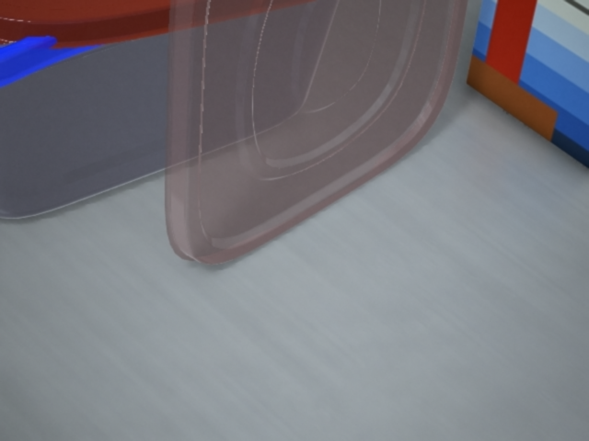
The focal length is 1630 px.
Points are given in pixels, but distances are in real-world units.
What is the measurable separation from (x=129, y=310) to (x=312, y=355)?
5.7cm

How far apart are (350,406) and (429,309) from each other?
48mm

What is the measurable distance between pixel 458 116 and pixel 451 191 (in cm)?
4.0

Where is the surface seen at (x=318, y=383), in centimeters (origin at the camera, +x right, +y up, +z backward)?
(0.7, -4.8, -47.8)

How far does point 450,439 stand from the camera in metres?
0.467

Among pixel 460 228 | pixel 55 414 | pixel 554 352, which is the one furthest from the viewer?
pixel 460 228

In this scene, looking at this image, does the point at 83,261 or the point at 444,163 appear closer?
the point at 83,261

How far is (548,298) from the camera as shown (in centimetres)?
51.2

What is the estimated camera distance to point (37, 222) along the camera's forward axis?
0.516 metres

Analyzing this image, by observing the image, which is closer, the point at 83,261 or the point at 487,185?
the point at 83,261

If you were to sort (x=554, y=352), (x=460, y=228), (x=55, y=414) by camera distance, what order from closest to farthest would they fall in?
(x=55, y=414) < (x=554, y=352) < (x=460, y=228)

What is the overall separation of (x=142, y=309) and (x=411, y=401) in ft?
0.283

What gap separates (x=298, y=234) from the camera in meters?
0.522

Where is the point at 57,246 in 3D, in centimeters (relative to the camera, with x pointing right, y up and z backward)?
(-7.4, -0.8, -50.9)

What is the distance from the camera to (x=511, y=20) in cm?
55.2

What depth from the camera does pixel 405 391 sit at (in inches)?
18.85

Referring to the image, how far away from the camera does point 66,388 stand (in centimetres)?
46.9

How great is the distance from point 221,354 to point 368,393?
4.5 cm

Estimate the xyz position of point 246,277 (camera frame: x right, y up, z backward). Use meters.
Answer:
(-0.015, -0.018, -0.507)

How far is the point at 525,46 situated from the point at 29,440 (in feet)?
0.713

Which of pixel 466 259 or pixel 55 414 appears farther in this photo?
pixel 466 259

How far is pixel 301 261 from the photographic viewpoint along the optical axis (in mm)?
514

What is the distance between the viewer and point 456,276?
51.5cm
